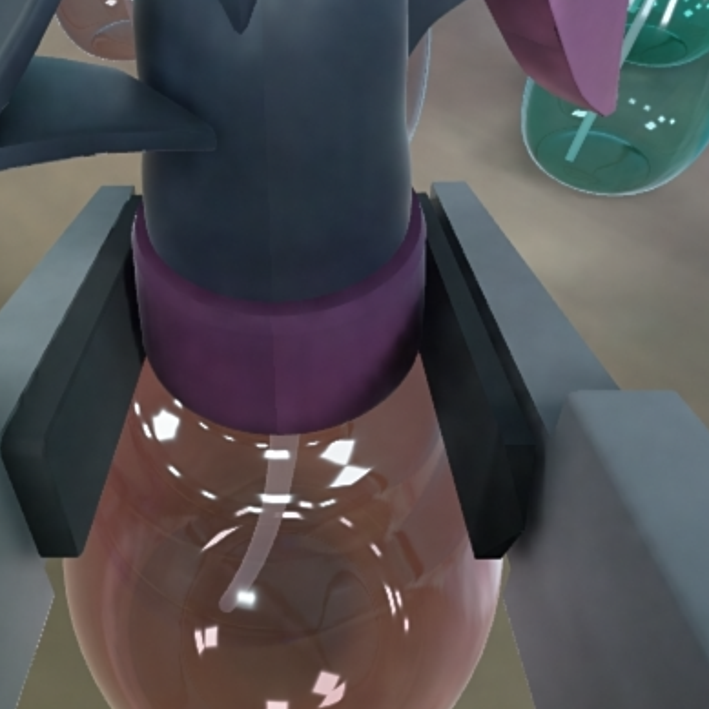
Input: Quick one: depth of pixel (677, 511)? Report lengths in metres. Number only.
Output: 0.033
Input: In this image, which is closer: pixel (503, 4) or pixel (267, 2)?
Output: pixel (267, 2)
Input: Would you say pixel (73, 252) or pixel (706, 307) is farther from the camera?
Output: pixel (706, 307)
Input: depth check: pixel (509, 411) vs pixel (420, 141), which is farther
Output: pixel (420, 141)
